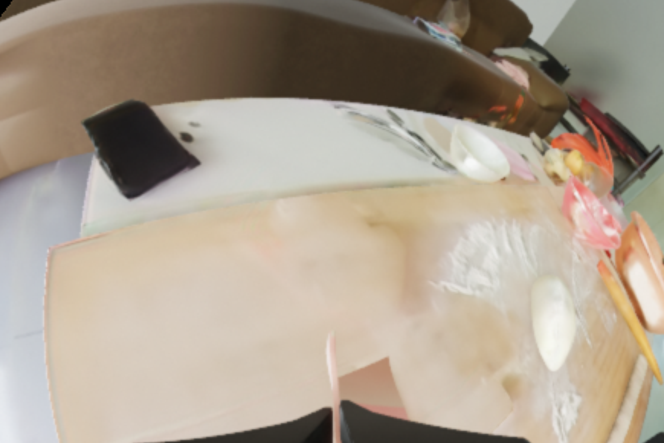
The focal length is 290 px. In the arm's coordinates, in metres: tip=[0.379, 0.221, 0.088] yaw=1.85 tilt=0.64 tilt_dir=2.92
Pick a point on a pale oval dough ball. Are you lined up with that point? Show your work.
Pale oval dough ball: at (556, 336)
Spot straight below the gripper: (297, 420)
Offset right in the image ≈ 0.237 m
Offset up in the image ≈ 0.057 m
Image right, in the arm's axes = (cos(yaw), sin(yaw)) = (cos(1.85), sin(1.85)) = (-0.276, 0.961)
Image up, in the arm's axes = (-sin(yaw), cos(yaw)) = (-0.961, -0.276)
Move = offset right × image right + offset up × image up = 0.237 × (-0.276, 0.961) + 0.057 × (-0.961, -0.276) = (-0.120, 0.212) m
Goal = tip + move = (0.379, 0.221) + (-0.120, 0.212) = (0.259, 0.433) m
Distance to move = √((-0.120)² + 0.212²) = 0.244 m
Lined up (within 0.02 m)? 0.244 ≥ 0.02, so no
